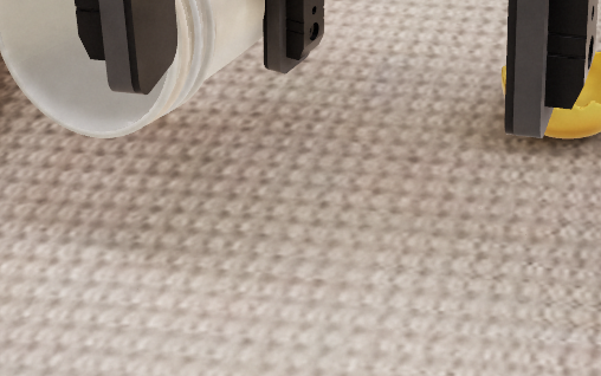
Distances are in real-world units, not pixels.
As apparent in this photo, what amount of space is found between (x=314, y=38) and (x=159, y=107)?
2.98 inches

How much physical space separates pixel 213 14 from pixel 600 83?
175mm

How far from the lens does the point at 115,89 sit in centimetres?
35.1

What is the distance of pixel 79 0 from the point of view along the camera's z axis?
0.347 m

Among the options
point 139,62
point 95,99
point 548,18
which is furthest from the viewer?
point 95,99

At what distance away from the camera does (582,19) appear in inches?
12.53

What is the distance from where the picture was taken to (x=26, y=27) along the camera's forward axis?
0.594 meters

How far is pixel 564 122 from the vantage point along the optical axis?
63.7 centimetres

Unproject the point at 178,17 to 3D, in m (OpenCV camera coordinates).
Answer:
(-0.038, -0.053, 0.554)

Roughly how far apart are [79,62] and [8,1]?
0.035 metres

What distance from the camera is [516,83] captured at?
1.063 feet

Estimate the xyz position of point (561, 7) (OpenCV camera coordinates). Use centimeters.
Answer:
(4.6, -3.2, 31.8)

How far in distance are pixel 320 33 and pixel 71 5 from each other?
85mm

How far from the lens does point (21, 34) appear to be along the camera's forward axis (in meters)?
0.593

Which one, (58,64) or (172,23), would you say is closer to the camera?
(172,23)

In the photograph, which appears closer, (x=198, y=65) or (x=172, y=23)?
(x=172, y=23)

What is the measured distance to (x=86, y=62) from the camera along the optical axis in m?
0.609

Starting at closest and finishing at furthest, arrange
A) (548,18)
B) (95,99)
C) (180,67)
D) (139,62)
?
(548,18)
(139,62)
(180,67)
(95,99)

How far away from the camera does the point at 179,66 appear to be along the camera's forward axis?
561 millimetres

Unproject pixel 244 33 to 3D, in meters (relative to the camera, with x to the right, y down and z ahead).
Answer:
(-0.019, -0.051, 0.595)

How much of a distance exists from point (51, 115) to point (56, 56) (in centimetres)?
2.6
